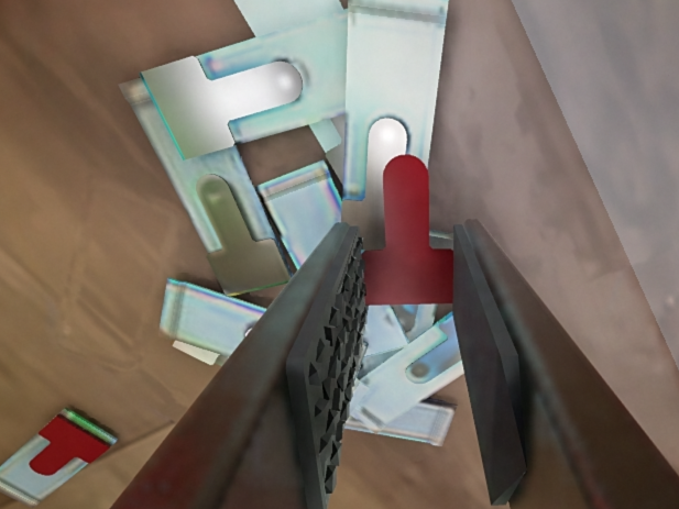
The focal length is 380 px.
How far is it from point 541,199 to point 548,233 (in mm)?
11

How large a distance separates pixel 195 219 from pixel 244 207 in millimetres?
16

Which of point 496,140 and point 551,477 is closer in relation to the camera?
point 551,477

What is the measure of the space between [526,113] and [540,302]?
66mm

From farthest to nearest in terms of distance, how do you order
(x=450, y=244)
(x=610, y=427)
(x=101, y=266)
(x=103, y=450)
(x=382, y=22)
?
(x=103, y=450) → (x=101, y=266) → (x=450, y=244) → (x=382, y=22) → (x=610, y=427)

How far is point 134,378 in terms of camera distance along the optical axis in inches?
6.26

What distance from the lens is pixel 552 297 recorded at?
0.11 meters

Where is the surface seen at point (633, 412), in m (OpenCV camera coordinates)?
(0.112, 0.060, 0.125)

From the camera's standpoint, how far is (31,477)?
0.19m

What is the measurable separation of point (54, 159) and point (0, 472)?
146 mm

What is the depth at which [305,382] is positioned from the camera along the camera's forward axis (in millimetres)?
45

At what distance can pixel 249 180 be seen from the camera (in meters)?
0.11

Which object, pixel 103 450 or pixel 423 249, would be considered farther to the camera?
pixel 103 450

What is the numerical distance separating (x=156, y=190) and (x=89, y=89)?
0.03m

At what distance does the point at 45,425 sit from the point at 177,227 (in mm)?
102

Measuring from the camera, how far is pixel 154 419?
16.7 cm

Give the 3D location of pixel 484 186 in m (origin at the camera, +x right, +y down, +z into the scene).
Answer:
(0.043, -0.020, 0.101)

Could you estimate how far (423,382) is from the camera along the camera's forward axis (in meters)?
0.13

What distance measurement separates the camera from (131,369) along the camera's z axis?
157 millimetres

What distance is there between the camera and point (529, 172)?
9.6 cm

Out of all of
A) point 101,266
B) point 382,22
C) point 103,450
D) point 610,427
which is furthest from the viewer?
point 103,450

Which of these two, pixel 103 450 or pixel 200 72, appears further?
pixel 103 450

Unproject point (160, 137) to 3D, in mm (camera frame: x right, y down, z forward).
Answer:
(-45, -32, 112)
